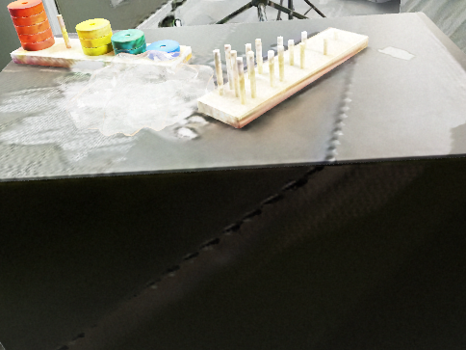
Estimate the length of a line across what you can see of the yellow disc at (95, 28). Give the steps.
Actual size ~ 3.7 cm
Endpoints: (76, 28), (111, 28)
Size in pixels = 111 - 76 = 35 px
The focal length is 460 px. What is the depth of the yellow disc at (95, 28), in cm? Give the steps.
Depth = focal length * actual size / size in pixels = 460 * 3.7 / 35 = 48.6 cm
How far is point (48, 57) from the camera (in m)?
0.523
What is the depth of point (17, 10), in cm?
51.0
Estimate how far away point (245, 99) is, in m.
0.411
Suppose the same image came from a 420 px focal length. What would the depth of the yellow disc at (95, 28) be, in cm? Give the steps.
Depth = focal length * actual size / size in pixels = 420 * 3.7 / 35 = 44.4 cm
